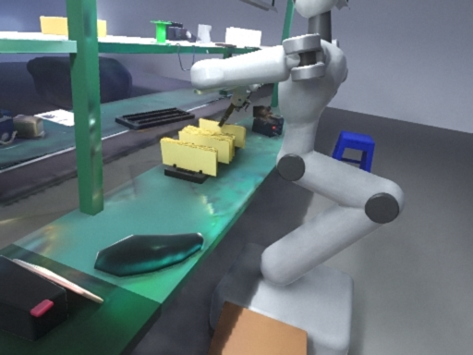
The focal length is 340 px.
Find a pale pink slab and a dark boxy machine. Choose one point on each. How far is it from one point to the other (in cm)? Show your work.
Pale pink slab: at (44, 274), depth ≈ 61.9 cm
Dark boxy machine: at (267, 123), depth ≈ 188.8 cm
Offset in the image plane ≈ 71.3 cm
Depth offset = 188.8 - 61.9 = 126.9 cm
Total distance = √(offset in the image plane² + depth offset²) = √(71.3² + 126.9²) = 145.6 cm
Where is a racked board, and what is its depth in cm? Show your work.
Pixel: (199, 158)
Edges: (161, 151), (216, 164)
Apparent size = √((216 - 161)² + (164 - 151)²) = 57 px
Real size ≈ 21.6 cm
Distance = focal length · real size / apparent size = 340 · 21.6 / 57 = 128.8 cm
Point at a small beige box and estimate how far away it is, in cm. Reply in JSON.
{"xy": [24, 127], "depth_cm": 136.3}
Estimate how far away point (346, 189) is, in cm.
119.4
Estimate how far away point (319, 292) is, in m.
1.466
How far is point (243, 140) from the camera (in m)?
1.545
